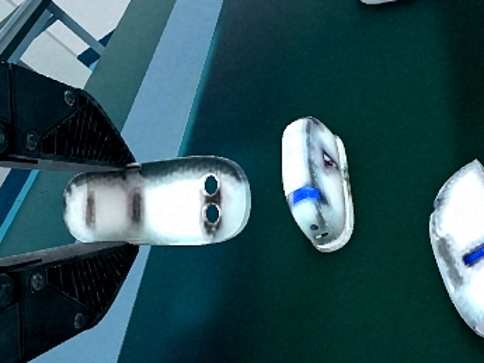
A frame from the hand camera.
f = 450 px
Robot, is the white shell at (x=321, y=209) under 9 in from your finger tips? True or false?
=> True.
